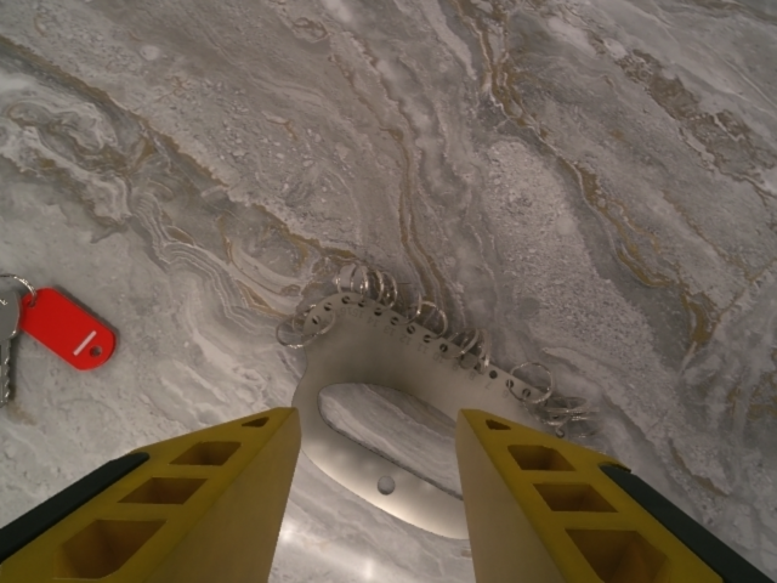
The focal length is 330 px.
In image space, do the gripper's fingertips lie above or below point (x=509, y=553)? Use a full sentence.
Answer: In the photo, the gripper's fingertips are above point (x=509, y=553).
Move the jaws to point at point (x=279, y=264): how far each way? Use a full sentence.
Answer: The sideways and vertical offset from the gripper's axis to point (x=279, y=264) is 5.6cm to the left and 1.4cm up.
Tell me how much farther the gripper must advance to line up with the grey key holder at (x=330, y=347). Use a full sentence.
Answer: Only counting the approach direction, the grey key holder at (x=330, y=347) is forward of the fingertip plane by 6.5cm.
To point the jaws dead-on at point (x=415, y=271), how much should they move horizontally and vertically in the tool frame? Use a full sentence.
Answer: Aligning the claw with point (x=415, y=271) in the gripper's own frame takes 1.6cm to the right and 0.9cm up.
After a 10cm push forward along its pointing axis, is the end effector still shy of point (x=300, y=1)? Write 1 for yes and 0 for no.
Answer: 1
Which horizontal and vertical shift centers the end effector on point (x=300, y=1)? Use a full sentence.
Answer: Getting the TCP in line with point (x=300, y=1) takes 5.6cm to the left and 15.3cm up.
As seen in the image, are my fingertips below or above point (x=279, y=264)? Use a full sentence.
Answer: The fingertips appear below point (x=279, y=264) in the image.
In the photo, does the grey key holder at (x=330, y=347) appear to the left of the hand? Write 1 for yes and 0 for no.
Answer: 1
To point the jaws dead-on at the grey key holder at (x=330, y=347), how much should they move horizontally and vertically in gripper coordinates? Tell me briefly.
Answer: Move the gripper 2.7cm to the left and 2.1cm down.
